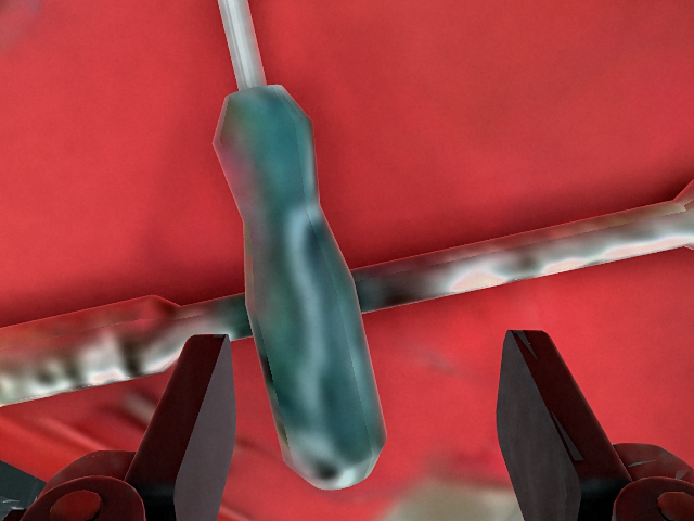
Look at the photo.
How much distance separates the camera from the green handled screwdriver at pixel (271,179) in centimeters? In camera coordinates, the green handled screwdriver at pixel (271,179) has a depth of 15.0 cm.
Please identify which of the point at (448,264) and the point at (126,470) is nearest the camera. Between the point at (448,264) and the point at (126,470), the one more in the foreground is the point at (126,470).
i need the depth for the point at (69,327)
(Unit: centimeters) The camera is separated from the point at (69,327) by 18.3 cm.
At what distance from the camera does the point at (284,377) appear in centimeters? As far as I can tell, the point at (284,377) is 15.5 cm from the camera.
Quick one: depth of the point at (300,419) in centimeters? Relative to the camera, the point at (300,419) sits at a depth of 15.6 cm.
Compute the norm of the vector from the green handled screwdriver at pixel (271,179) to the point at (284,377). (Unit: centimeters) The green handled screwdriver at pixel (271,179) and the point at (284,377) are 4.7 cm apart.
